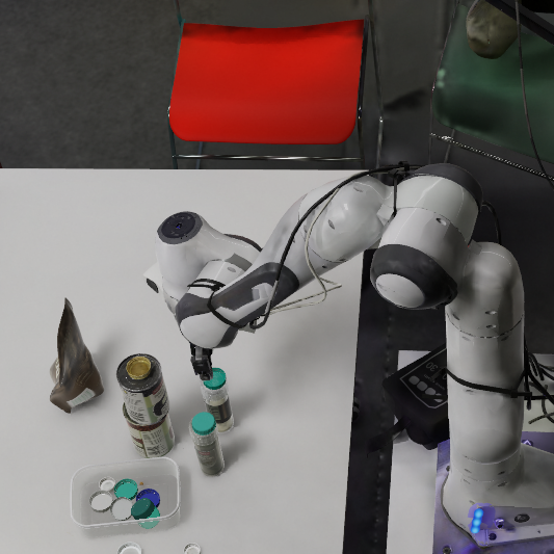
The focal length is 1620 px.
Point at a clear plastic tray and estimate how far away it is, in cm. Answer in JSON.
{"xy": [162, 471], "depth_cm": 278.8}
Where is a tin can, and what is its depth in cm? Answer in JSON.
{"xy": [148, 447], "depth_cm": 278.8}
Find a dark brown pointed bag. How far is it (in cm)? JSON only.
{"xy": [72, 349], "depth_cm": 279.5}
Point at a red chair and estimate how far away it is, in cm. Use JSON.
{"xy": [290, 62], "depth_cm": 381.9}
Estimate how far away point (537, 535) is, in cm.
261.3
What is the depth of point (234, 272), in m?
2.415
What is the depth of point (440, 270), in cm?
212.0
